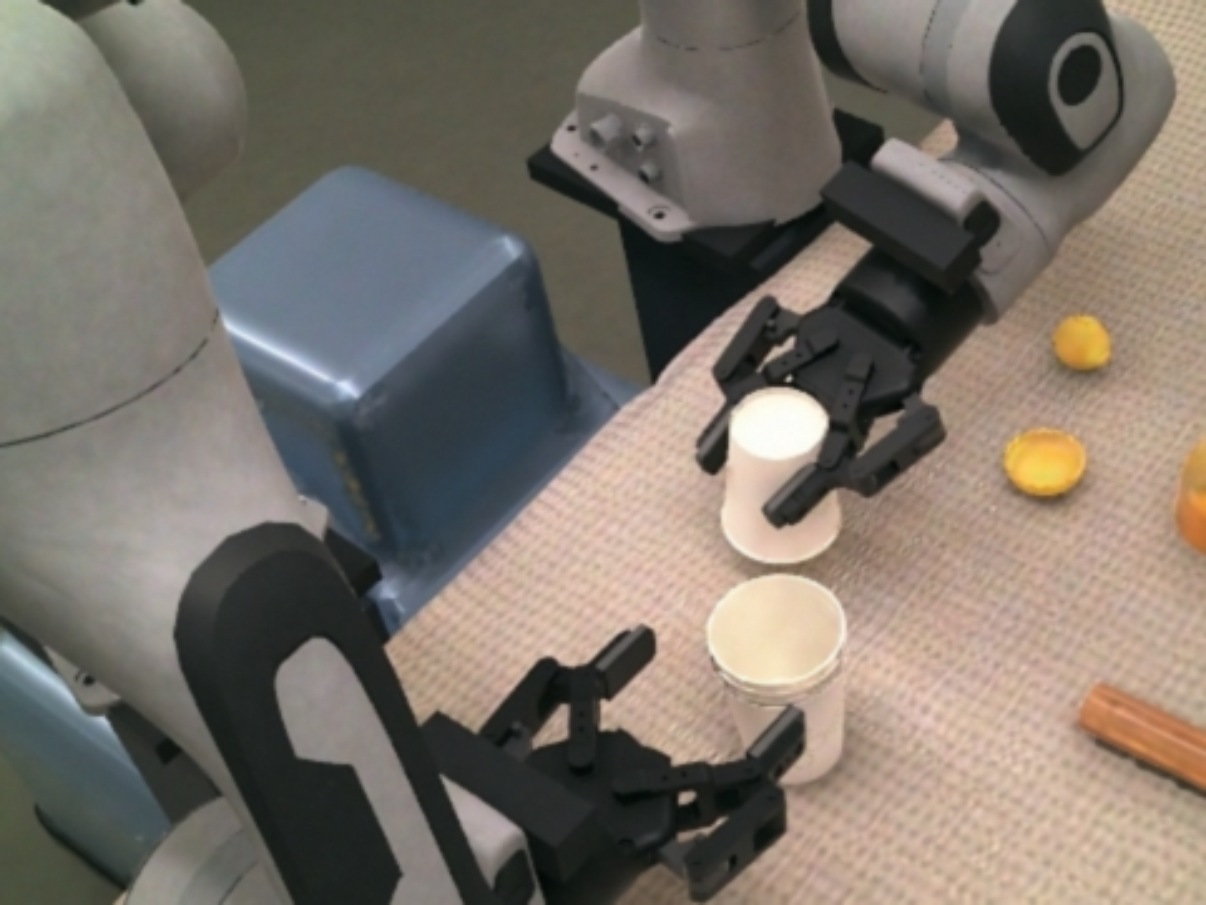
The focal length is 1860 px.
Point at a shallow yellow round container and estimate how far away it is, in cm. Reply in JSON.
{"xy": [1061, 453], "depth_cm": 111.8}
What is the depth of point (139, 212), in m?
0.531
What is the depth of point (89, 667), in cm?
56.6
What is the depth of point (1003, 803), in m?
0.968
